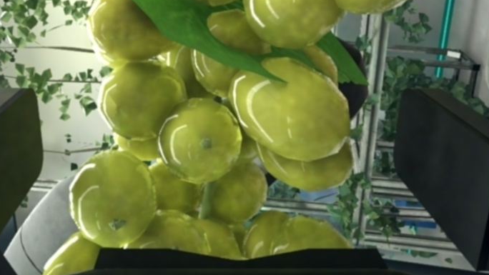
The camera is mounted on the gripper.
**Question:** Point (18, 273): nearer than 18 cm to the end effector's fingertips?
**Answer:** No.

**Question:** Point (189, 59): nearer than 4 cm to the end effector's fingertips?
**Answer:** Yes.

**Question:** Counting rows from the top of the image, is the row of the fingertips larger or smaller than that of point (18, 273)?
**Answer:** Smaller.

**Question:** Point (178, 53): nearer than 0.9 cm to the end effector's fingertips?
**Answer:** No.

